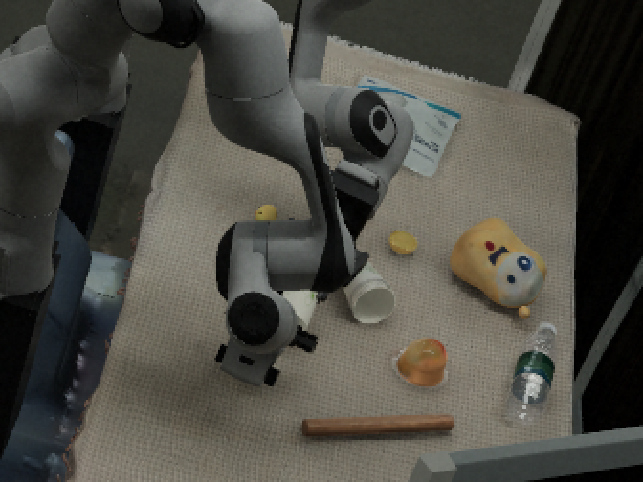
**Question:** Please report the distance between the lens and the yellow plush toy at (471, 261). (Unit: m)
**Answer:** 3.30 m from the camera.

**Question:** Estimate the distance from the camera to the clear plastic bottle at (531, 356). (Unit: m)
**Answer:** Depth: 3.16 m.

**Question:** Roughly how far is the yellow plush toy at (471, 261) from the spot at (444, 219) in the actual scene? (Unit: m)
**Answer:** I'd say 0.20 m.

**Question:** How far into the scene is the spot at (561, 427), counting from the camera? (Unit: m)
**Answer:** Roughly 3.15 m from the viewpoint.

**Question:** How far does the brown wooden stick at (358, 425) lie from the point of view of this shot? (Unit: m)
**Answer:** Maybe 2.98 m.

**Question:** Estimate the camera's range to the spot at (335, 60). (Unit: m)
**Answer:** It's roughly 3.77 m from the lens.

